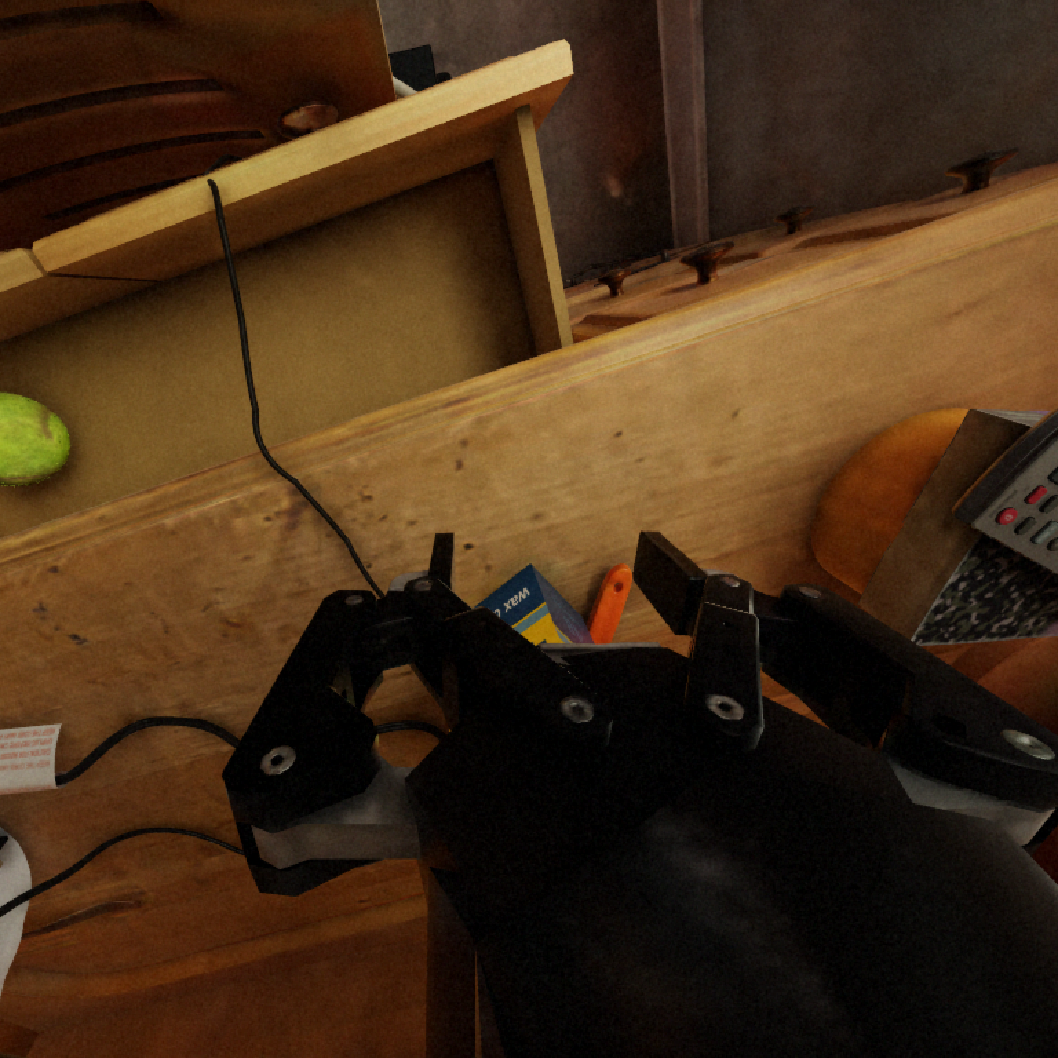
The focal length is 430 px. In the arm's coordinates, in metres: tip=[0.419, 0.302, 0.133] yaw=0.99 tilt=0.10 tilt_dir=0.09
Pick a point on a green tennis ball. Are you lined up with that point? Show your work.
Green tennis ball: at (14, 440)
Where the gripper would land: (512, 482)
Offset right in the image ≈ -0.312 m
Offset up in the image ≈ 0.007 m
Image right, in the arm's axes = (cos(yaw), sin(yaw)) = (cos(0.99), sin(0.99)) = (0.549, 0.836)
Image up, in the arm's axes = (-sin(yaw), cos(yaw)) = (-0.836, 0.549)
Move = offset right · image right + offset up · image up = -0.312 · (0.549, 0.836) + 0.007 · (-0.836, 0.549) = (-0.177, -0.257) m
Target = tip + move = (0.419, 0.302) + (-0.177, -0.257) = (0.242, 0.045) m
Distance to move = √((-0.177)² + (-0.257)²) = 0.312 m
Lined up (within 0.02 m)? 0.312 ≥ 0.02, so no
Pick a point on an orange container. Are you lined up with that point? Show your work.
Orange container: at (868, 526)
Where the gripper would land: (512, 482)
Offset right in the image ≈ 0.188 m
Offset up in the image ≈ -0.017 m
Image right, in the arm's axes = (cos(yaw), sin(yaw)) = (cos(0.99), sin(0.99)) = (0.549, 0.836)
Image up, in the arm's axes = (-sin(yaw), cos(yaw)) = (-0.836, 0.549)
Move = offset right · image right + offset up · image up = 0.188 · (0.549, 0.836) + (-0.017) · (-0.836, 0.549) = (0.117, 0.148) m
Target = tip + move = (0.419, 0.302) + (0.117, 0.148) = (0.536, 0.450) m
Distance to move = √(0.117² + 0.148²) = 0.189 m
Lined up (within 0.02 m)? 0.189 ≥ 0.02, so no
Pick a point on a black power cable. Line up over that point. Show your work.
Black power cable: at (29, 772)
Where the gripper would land: (512, 482)
Offset right in the image ≈ -0.305 m
Offset up in the image ≈ -0.179 m
Image right, in the arm's axes = (cos(yaw), sin(yaw)) = (cos(0.99), sin(0.99)) = (0.549, 0.836)
Image up, in the arm's axes = (-sin(yaw), cos(yaw)) = (-0.836, 0.549)
Move = offset right · image right + offset up · image up = -0.305 · (0.549, 0.836) + (-0.179) · (-0.836, 0.549) = (-0.018, -0.353) m
Target = tip + move = (0.419, 0.302) + (-0.018, -0.353) = (0.401, -0.051) m
Distance to move = √((-0.018)² + (-0.353)²) = 0.353 m
Lined up before moving (within 0.02 m)? 0.353 ≥ 0.02, so no
